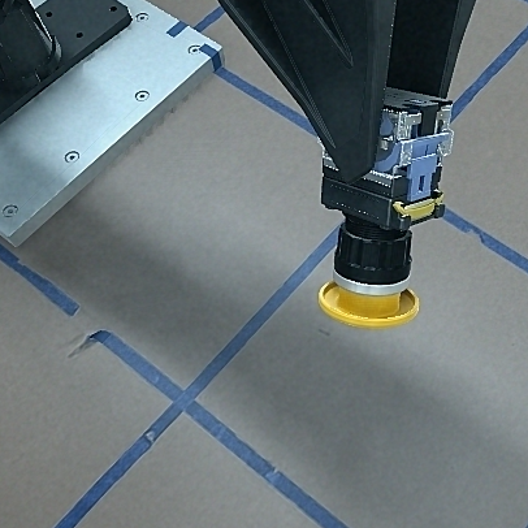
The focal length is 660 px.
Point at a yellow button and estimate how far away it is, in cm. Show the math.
Pixel: (424, 133)
Edges: (363, 327), (391, 87)
Span in pixels = √((391 − 363)² + (327 − 87)²) = 242 px
Real span ≈ 8.2 cm
Depth = focal length × real span / span in pixels = 660 × 8.2 / 242 = 22.4 cm
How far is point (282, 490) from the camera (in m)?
0.439
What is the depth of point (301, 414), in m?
0.460
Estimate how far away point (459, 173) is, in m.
0.538
